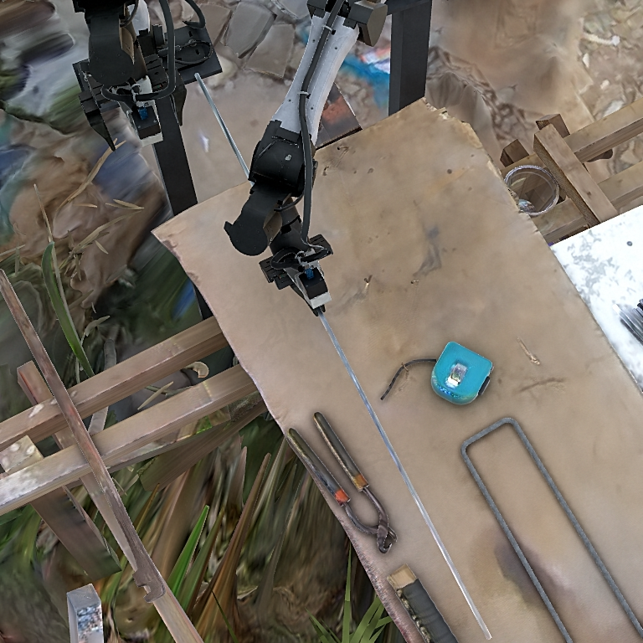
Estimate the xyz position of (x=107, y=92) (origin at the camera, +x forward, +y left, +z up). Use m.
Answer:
(2.083, 0.278, 0.297)

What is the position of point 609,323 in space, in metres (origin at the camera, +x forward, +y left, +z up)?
(2.429, -0.436, -0.003)

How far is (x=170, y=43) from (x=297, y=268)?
380 millimetres

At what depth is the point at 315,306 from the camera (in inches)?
87.75

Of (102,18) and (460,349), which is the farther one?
(460,349)

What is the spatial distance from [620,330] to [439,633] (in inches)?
21.39

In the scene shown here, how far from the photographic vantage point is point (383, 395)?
2.38m

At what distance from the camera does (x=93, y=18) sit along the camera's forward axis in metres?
2.02

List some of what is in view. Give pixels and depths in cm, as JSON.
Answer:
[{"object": "teal tape measure", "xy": [455, 386], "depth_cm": 235.4}, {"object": "steel rod", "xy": [406, 480], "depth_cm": 224.6}]

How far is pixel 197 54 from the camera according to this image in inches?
101.18

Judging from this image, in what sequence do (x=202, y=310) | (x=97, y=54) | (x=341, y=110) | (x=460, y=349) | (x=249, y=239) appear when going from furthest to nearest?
(x=202, y=310) > (x=341, y=110) > (x=460, y=349) > (x=249, y=239) > (x=97, y=54)

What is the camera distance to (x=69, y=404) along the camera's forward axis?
8.057 feet

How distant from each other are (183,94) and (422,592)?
2.518ft

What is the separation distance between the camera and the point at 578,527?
230.8cm

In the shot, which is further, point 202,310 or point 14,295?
point 202,310

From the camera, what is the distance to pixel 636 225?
247.2 cm

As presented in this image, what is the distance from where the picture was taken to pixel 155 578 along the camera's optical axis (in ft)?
7.81

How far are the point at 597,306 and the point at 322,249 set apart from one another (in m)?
0.49
